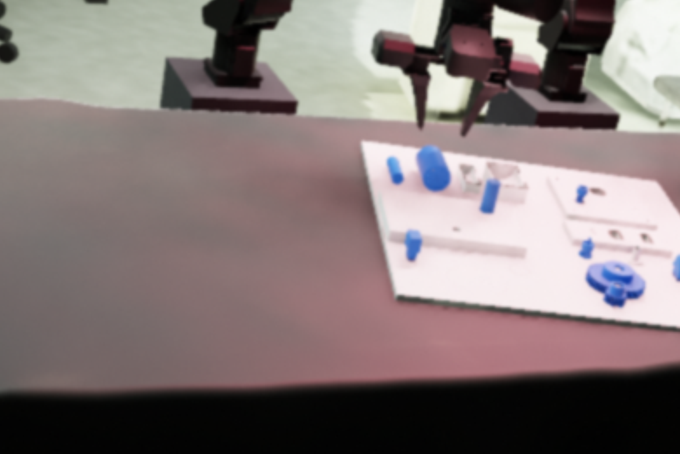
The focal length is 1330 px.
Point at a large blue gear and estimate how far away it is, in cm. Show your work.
Position in the image: (595, 275)
Opposite edges: (586, 272), (644, 285)
Size in pixels = sqrt((644 - 586)**2 + (285 - 272)**2) = 59 px
True size ~ 6.3 cm
Distance = focal length * true size / size in pixels = 1330 * 6.3 / 59 = 142.0 cm
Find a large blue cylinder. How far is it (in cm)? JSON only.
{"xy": [433, 173], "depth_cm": 151.4}
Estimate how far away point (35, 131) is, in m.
1.468
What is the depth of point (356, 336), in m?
1.207
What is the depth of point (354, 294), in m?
1.278
